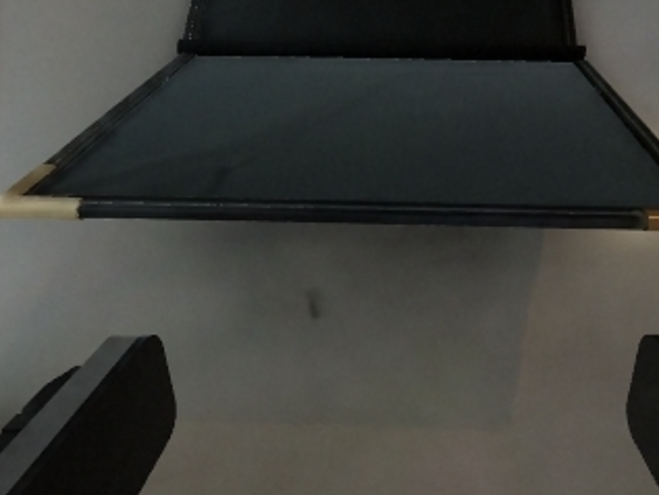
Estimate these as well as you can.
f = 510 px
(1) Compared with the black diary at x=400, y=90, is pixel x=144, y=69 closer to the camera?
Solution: no
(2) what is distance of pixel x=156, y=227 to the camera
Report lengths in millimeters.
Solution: The camera sees pixel x=156, y=227 at a depth of 262 mm.
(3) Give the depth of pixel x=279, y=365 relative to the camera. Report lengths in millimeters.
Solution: The distance from the camera to pixel x=279, y=365 is 230 mm.
